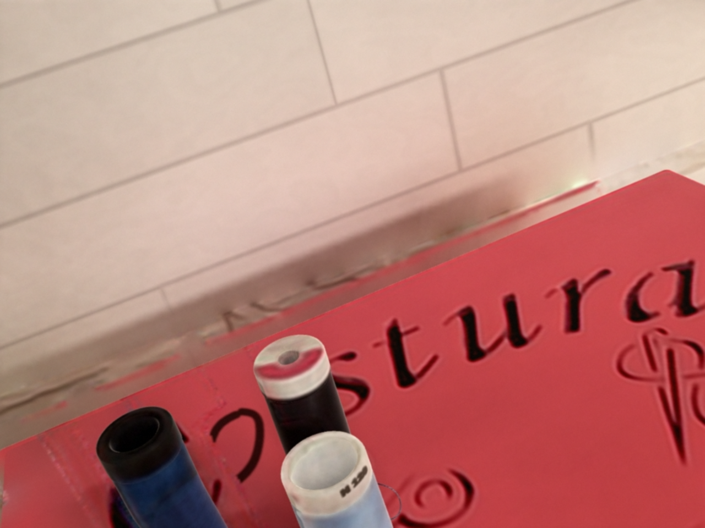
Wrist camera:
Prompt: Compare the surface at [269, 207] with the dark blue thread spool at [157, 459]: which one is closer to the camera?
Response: the dark blue thread spool at [157, 459]

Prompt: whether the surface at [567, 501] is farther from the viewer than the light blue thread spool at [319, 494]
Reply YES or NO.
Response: YES

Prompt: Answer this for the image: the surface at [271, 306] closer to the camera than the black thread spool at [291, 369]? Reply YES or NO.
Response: NO

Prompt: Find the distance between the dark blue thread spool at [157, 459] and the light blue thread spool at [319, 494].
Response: 0.046 metres

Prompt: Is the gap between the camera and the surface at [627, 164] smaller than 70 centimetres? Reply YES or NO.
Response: YES

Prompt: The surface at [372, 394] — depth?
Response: 0.261 metres

